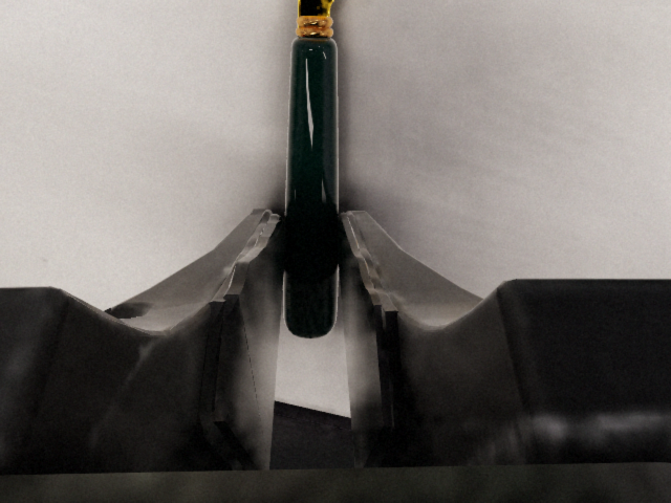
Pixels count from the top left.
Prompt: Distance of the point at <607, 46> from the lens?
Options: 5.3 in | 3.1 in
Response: 5.3 in

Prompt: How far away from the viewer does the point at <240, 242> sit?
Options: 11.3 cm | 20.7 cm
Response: 11.3 cm

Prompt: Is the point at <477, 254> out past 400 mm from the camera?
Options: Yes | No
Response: No

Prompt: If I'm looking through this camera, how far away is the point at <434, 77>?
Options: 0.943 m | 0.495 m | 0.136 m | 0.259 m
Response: 0.136 m

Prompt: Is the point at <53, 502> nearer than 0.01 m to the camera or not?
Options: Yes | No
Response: No

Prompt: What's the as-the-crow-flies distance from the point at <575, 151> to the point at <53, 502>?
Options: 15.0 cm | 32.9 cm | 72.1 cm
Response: 15.0 cm

